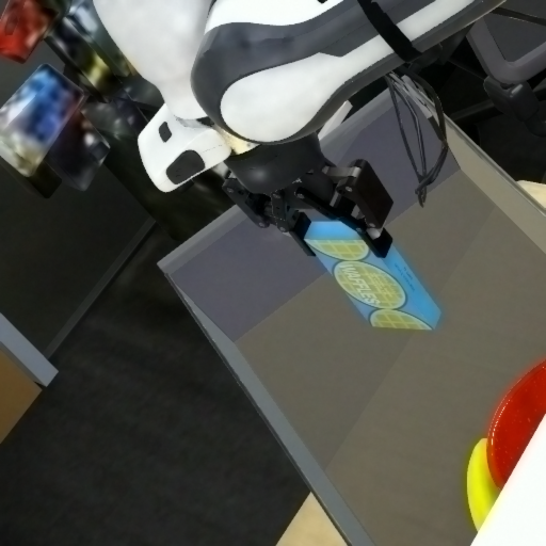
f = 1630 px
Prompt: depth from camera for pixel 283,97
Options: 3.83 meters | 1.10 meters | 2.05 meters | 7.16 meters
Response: 1.10 meters

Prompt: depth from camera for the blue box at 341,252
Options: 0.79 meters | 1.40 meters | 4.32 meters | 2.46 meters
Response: 1.40 meters

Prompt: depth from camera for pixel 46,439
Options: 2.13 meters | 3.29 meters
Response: 3.29 meters

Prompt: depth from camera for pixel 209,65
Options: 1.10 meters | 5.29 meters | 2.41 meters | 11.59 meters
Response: 1.10 meters

